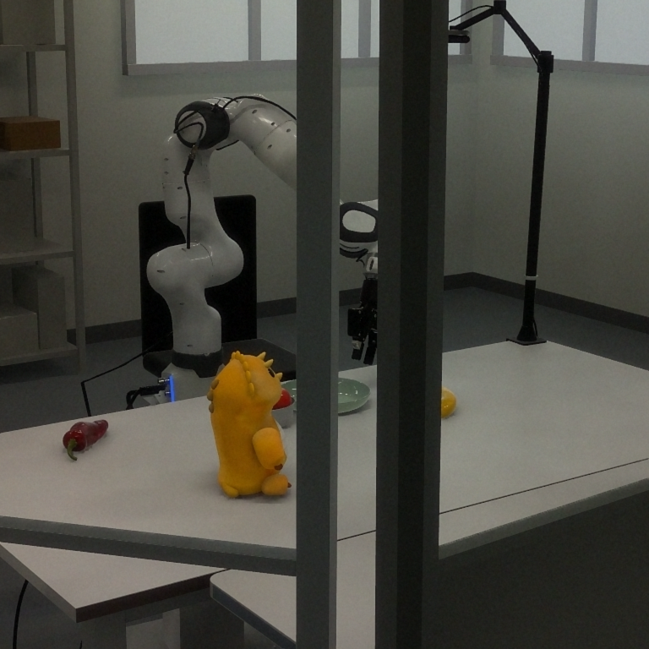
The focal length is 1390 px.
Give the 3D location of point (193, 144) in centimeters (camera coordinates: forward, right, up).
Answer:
(299.4, -28.3, 38.6)

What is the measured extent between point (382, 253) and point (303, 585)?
13.27 inches

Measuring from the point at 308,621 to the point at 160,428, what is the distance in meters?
1.41

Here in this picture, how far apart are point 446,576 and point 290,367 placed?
2.87 m

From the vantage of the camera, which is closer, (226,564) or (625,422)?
(226,564)

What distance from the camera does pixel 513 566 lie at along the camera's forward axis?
142.4 centimetres

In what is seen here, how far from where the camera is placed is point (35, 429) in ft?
8.91

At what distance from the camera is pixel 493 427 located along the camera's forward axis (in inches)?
108.22

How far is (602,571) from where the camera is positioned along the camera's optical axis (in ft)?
4.97

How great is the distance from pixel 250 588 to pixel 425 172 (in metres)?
0.95

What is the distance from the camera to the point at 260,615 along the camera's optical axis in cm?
193.0

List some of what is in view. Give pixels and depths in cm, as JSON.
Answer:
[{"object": "red chili pepper", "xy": [77, 441], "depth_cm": 257.4}, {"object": "yellow dinosaur plush toy", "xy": [241, 439], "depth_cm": 233.6}]

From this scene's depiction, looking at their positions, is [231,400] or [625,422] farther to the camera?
[625,422]

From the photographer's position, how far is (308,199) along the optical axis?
1.26 meters

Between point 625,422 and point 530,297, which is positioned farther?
point 530,297

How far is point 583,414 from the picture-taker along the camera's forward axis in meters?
2.83

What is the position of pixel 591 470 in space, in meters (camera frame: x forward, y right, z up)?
(2.507, 0.480, -0.263)

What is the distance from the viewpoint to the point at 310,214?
4.138ft
